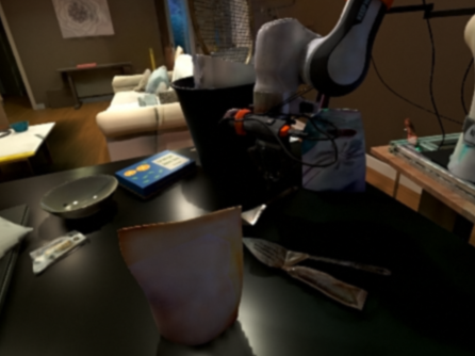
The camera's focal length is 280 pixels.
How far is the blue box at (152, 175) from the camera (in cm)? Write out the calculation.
Real size ≈ 20.7 cm
Endpoints: (125, 188), (192, 158)
Size in the image = sqrt((192 - 125)^2 + (188 - 158)^2) = 73 px
Distance = focal length * real size / size in the image = 280 * 20.7 / 73 = 79.4 cm
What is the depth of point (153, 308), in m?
0.365
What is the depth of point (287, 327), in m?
0.395
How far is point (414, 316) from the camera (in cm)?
39.9
